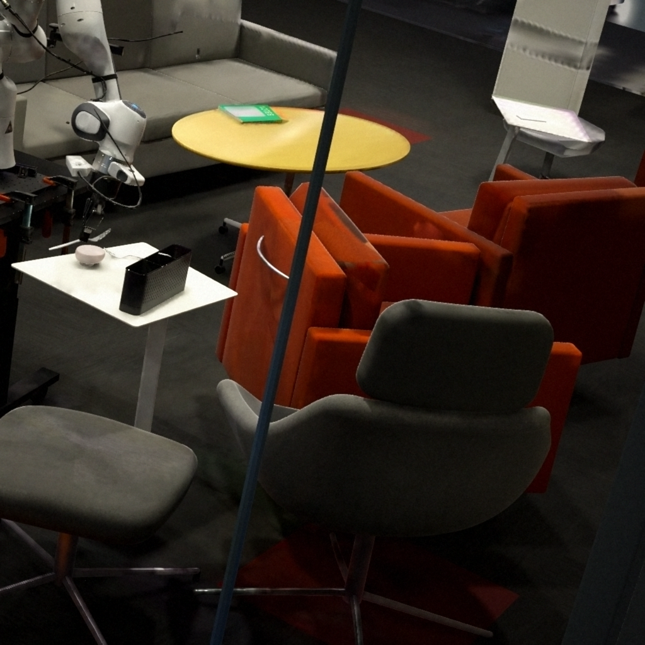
please estimate depth for the pale pink tableware at (93, 252)
(A) 3.72 metres
(B) 7.17 metres
Answer:
A
What's the camera depth reading for the grey lounge chair at (421, 370)?
(A) 1.54 metres
(B) 3.01 metres
(C) 5.89 metres
Answer:
B
What's the distance to the footstool at (73, 452) from the camera position?
(A) 10.20 metres
(B) 4.84 metres
(C) 7.03 metres
(D) 3.33 metres
Answer:
D
What is the distance between the camera and the point at (492, 332)?
(A) 1.76 metres
(B) 2.99 metres
Answer:
B
How far does the footstool at (73, 452) sit from the pale pink tableware at (93, 252)?
(A) 0.62 metres
(B) 0.32 metres
Answer:
A
Is the gap between the camera and the point at (283, 499) smaller than 2 metres?
(A) Yes
(B) No
Answer:
B
What distance separates the grey lounge chair at (421, 370) from the point at (492, 332)?
(A) 0.08 metres
(B) 0.17 metres
Answer:
B
At what distance from the camera does the point at (111, 272) appear?
(A) 3.73 metres
(B) 1.95 metres
Answer:
A
